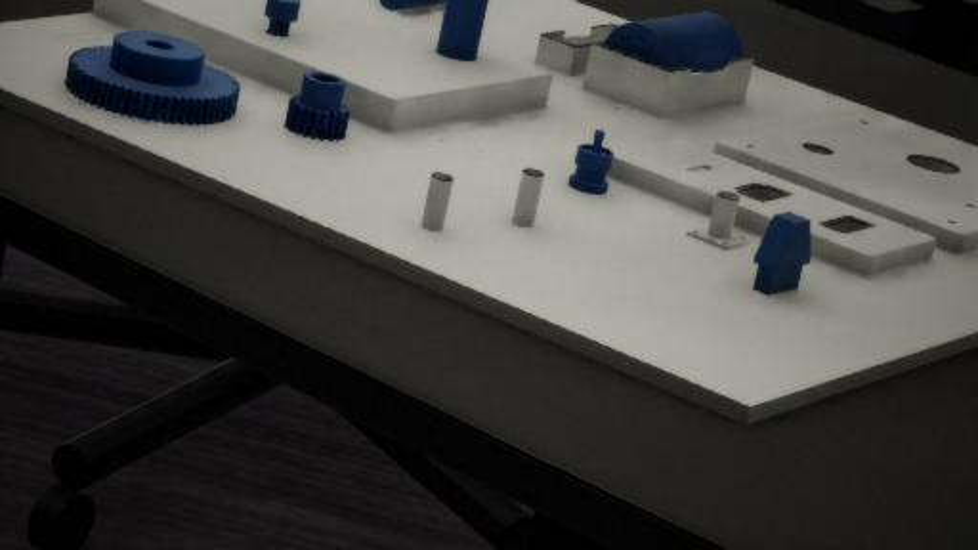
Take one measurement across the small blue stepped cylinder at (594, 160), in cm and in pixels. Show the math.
Actual size ≈ 2.4 cm
Opposite edges: (586, 192), (603, 130)
Size in the image = √((603 - 586)² + (192 - 130)²) = 64 px
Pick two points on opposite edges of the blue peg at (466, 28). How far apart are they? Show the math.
Actual size ≈ 1.6 cm
Opposite edges: (441, 23), (481, 32)
Size in the image = √((481 - 441)² + (32 - 23)²) = 41 px
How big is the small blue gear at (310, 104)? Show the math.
Actual size ≈ 2.2 cm
Opposite edges: (288, 100), (349, 111)
Size in the image = √((349 - 288)² + (111 - 100)²) = 62 px
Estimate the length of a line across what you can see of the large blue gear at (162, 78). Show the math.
Actual size ≈ 6.2 cm
Opposite edges: (68, 60), (238, 94)
Size in the image = √((238 - 68)² + (94 - 60)²) = 173 px
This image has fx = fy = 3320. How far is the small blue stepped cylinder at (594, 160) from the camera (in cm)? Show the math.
Distance from the camera = focal length · actual size / size in the image = 3320 · 2.4 / 64 = 124.5 cm
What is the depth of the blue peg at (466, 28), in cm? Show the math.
Distance from the camera = focal length · actual size / size in the image = 3320 · 1.6 / 41 = 129.6 cm
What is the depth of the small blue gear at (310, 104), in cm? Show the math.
Distance from the camera = focal length · actual size / size in the image = 3320 · 2.2 / 62 = 117.8 cm
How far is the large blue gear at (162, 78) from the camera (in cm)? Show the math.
Distance from the camera = focal length · actual size / size in the image = 3320 · 6.2 / 173 = 119.0 cm
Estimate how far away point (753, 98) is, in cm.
139.2
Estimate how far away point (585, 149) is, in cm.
121.1
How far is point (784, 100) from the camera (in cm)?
140.0
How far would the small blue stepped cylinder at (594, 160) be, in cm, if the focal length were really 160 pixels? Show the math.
Distance from the camera = focal length · actual size / size in the image = 160 · 2.4 / 64 = 6.0 cm
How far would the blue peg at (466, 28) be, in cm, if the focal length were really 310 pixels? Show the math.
Distance from the camera = focal length · actual size / size in the image = 310 · 1.6 / 41 = 12.1 cm
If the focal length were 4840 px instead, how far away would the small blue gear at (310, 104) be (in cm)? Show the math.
Distance from the camera = focal length · actual size / size in the image = 4840 · 2.2 / 62 = 171.7 cm
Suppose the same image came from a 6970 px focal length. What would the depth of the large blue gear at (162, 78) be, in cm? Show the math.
Distance from the camera = focal length · actual size / size in the image = 6970 · 6.2 / 173 = 249.8 cm
